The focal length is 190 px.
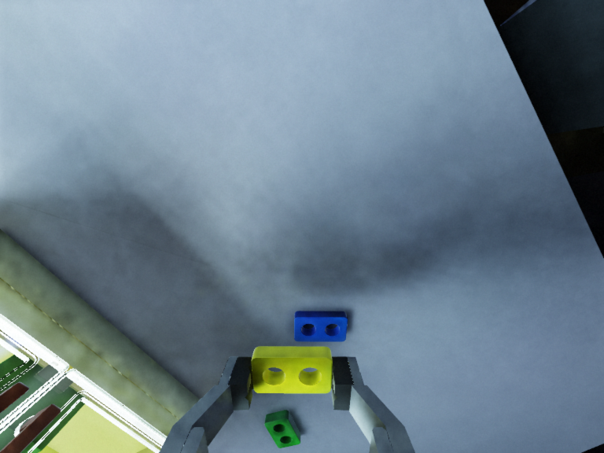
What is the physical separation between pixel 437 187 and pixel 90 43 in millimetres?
233

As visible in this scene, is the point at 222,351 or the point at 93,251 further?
the point at 222,351

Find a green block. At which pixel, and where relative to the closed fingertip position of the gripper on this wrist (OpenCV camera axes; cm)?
[282, 425], offset (-1.5, 12.9, 8.6)

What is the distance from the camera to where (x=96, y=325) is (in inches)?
6.14

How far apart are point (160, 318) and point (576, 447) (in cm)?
48.2

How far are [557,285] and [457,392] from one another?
0.137m

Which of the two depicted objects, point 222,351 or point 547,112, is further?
point 547,112

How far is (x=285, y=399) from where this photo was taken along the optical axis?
0.195 m

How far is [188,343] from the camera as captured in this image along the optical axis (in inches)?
6.80

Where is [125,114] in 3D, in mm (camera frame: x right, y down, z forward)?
(-111, -71, 120)

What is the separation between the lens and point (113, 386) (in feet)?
0.481

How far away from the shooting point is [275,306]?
0.531 ft

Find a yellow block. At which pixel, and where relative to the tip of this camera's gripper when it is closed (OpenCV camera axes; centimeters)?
[261,373], offset (-1.7, -0.1, -1.0)

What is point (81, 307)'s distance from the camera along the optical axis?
15.4 centimetres

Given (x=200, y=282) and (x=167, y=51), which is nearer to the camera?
(x=167, y=51)

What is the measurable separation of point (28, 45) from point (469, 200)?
292 mm

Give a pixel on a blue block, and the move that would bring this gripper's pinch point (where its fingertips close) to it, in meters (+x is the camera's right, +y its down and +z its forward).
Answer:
[321, 326], offset (0.022, 0.001, 0.044)

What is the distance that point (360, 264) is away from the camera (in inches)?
5.94

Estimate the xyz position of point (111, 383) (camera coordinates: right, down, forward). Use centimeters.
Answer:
(-14.7, 12.1, 14.6)

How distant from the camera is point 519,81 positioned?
0.116 m
